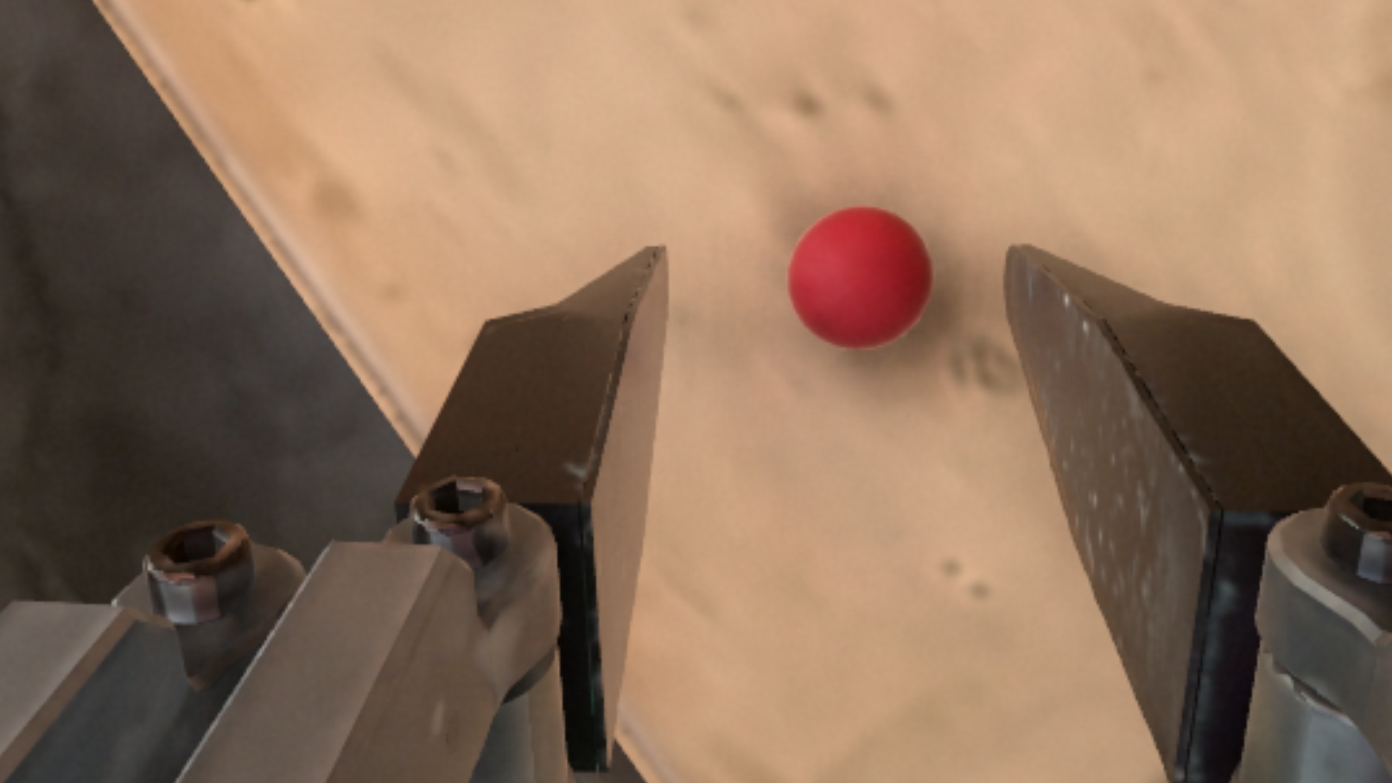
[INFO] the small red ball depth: 12.4 centimeters
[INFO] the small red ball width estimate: 1.5 centimeters
